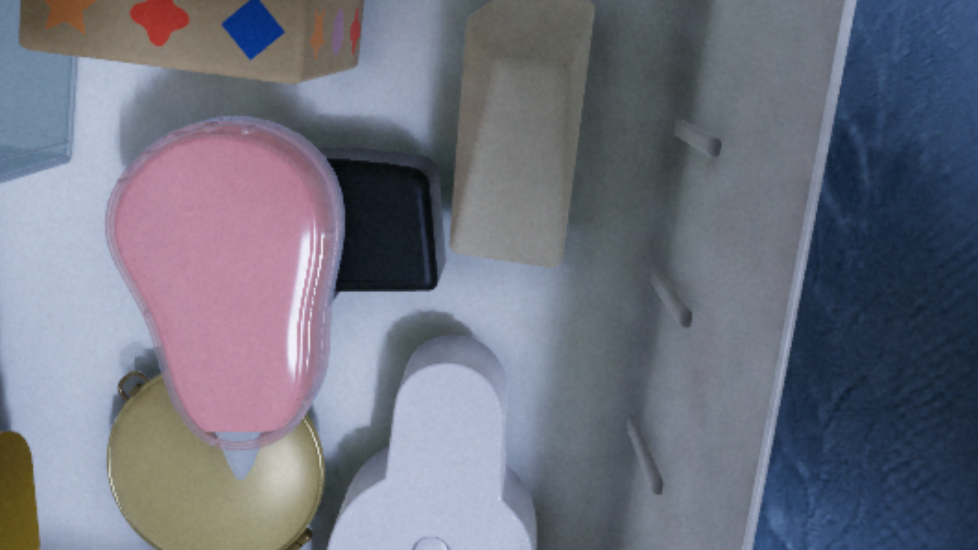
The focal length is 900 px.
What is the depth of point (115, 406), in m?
0.24
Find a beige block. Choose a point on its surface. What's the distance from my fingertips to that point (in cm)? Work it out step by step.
Where the fingertips would meet: at (525, 493), depth ≈ 7.9 cm
Beige block: at (536, 93), depth ≈ 18.2 cm
Ahead = object depth - fingertip depth = 18.2 - 7.9 = 10.3 cm
Right of the fingertips ≈ 0.4 cm
Down from the fingertips ≈ -4.2 cm
Distance = √(ahead² + right² + down²) = √(10.3² + 0.4² + (-4.2)²) = 11.1 cm
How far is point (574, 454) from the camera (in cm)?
24.0
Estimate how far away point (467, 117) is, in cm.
19.5
